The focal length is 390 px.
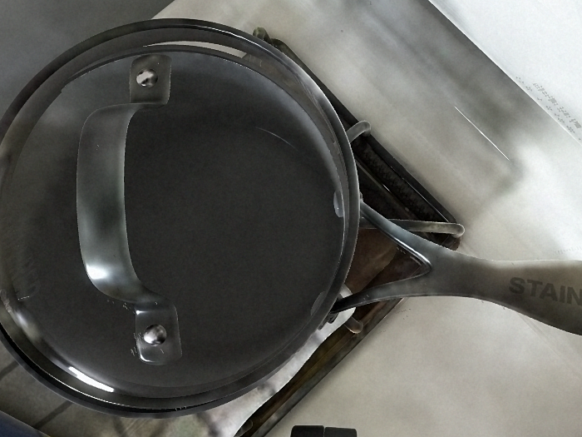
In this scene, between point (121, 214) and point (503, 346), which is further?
point (503, 346)

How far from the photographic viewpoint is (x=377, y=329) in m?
0.280

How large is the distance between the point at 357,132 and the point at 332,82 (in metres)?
0.068

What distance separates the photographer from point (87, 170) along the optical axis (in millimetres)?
136

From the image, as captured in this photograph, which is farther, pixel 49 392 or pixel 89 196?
pixel 49 392

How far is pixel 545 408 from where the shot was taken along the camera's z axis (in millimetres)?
254

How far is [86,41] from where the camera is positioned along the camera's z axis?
0.185 meters

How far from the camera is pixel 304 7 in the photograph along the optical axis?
31.3cm

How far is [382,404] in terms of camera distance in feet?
0.895

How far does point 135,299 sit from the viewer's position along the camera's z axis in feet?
0.493

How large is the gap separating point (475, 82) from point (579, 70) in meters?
0.121

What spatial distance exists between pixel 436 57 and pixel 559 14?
0.142 metres

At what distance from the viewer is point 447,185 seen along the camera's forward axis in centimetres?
28.2

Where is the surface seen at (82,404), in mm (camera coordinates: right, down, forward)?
(-81, 75, 177)

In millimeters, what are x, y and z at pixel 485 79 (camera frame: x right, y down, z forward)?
(129, -91, 234)

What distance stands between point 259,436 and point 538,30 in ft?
0.946

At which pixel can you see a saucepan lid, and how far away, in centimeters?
(168, 202), 16.5 centimeters

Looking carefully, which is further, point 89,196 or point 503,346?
point 503,346
